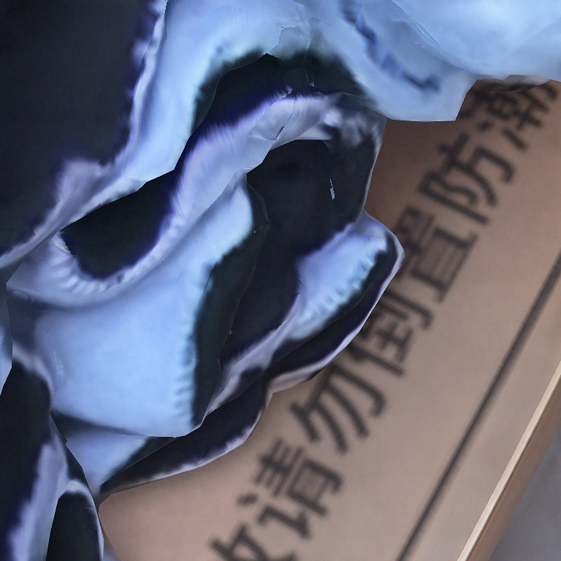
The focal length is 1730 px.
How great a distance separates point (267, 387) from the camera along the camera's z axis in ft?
1.618

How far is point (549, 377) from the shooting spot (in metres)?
0.497

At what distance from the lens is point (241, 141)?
1.375 feet

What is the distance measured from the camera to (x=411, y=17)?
418 millimetres

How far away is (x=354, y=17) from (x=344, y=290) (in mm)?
77

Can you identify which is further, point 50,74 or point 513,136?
point 513,136

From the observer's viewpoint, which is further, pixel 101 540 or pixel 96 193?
pixel 101 540

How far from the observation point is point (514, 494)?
1.866 ft

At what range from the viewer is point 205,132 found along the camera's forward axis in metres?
0.419

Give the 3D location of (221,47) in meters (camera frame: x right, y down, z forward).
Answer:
(-0.014, -0.055, 0.409)

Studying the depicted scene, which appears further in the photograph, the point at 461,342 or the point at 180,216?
the point at 461,342

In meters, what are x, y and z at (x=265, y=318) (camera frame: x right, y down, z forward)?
(-0.004, 0.010, 0.455)

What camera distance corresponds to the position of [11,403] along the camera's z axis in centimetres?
40.2

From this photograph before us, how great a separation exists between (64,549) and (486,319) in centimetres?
15.0

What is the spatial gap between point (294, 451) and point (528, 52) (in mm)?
143

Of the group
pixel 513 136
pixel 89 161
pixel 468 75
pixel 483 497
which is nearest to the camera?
pixel 89 161

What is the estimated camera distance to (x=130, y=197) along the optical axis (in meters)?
0.407

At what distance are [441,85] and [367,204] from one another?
0.261ft

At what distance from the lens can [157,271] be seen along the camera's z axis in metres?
0.416

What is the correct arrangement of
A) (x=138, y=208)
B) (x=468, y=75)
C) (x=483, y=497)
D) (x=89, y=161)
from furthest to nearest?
1. (x=483, y=497)
2. (x=468, y=75)
3. (x=138, y=208)
4. (x=89, y=161)

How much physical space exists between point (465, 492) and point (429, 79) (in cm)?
12.1

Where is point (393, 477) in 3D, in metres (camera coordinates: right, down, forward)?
(0.032, 0.055, 0.488)

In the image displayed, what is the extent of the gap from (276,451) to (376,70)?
11.8 centimetres
